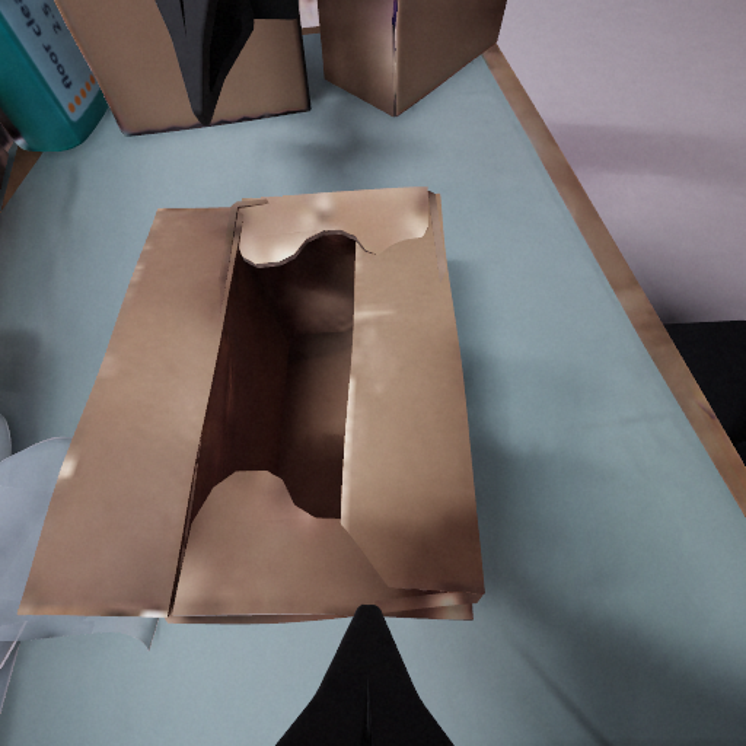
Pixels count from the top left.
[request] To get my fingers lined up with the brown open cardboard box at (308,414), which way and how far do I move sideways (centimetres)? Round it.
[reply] 5 centimetres left
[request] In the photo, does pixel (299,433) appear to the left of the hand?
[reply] yes
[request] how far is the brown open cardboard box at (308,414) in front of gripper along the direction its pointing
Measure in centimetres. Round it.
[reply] about 24 centimetres
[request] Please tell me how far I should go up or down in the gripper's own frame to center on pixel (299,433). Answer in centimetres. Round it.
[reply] 5 centimetres down
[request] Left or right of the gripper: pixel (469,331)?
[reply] right
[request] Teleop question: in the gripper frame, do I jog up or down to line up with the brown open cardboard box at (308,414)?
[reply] down
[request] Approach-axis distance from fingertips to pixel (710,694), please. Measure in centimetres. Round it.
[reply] about 12 centimetres
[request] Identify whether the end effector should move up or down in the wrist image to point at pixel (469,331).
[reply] up
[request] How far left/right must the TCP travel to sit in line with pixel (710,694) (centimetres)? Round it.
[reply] 20 centimetres right
